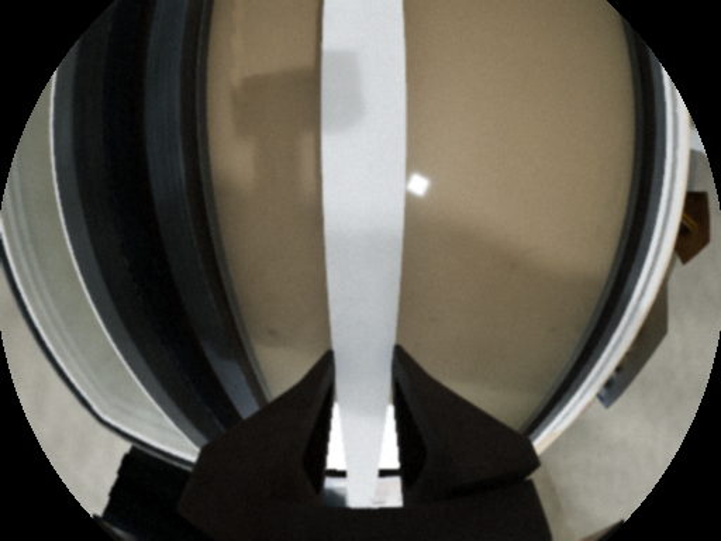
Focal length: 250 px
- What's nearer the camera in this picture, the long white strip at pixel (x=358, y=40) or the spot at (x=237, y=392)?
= long white strip at pixel (x=358, y=40)
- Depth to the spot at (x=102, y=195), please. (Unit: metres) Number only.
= 0.064
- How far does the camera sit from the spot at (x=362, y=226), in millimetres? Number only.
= 84
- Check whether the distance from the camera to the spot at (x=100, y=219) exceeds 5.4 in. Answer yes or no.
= no
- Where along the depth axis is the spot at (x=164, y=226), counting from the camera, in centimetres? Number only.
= 9.4
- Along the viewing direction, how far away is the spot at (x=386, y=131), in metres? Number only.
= 0.071
